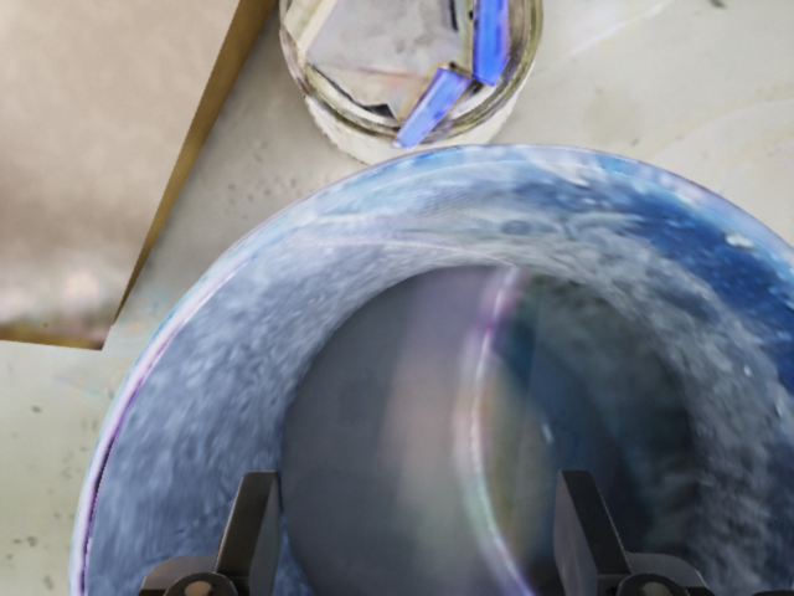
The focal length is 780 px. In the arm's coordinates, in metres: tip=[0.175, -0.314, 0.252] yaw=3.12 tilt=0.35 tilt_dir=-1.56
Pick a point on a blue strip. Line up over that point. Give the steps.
Blue strip: pixel (491, 16)
Going straight down, the gripper lands at: (411, 404)
Error right in the picture ≈ 0.046 m
Error up in the picture ≈ 0.219 m
Picture right, in the arm's axes = (cos(yaw), sin(yaw)) = (cos(3.12), sin(3.12)) = (-1.000, 0.022)
Picture up, in the arm's axes = (-sin(yaw), cos(yaw)) = (-0.022, -1.000)
Move = error right × picture right + error up × picture up = 0.046 × (-1.000, 0.022) + 0.219 × (-0.022, -1.000) = (-0.051, -0.218) m
Goal = tip + move = (0.175, -0.314) + (-0.051, -0.218) = (0.124, -0.532) m
Distance to move = √((-0.051)² + (-0.218)²) = 0.224 m
Lined up before moving (within 0.02 m)? 0.224 ≥ 0.02, so no
